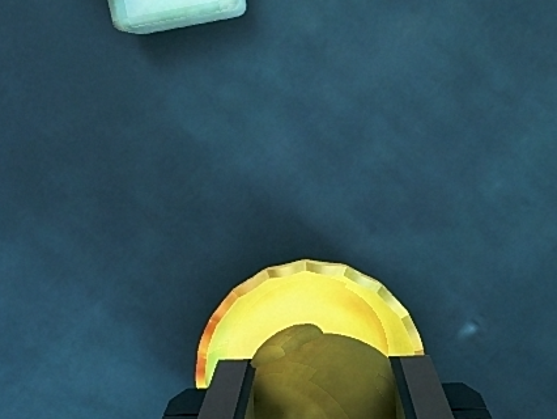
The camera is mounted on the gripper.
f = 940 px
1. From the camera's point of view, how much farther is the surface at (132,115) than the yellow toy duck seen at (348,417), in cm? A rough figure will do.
6cm
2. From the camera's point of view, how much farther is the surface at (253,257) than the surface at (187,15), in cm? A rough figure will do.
3cm
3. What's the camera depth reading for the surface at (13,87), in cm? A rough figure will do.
20cm
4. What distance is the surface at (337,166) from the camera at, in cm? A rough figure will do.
20cm
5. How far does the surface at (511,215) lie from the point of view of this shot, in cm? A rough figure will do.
20cm
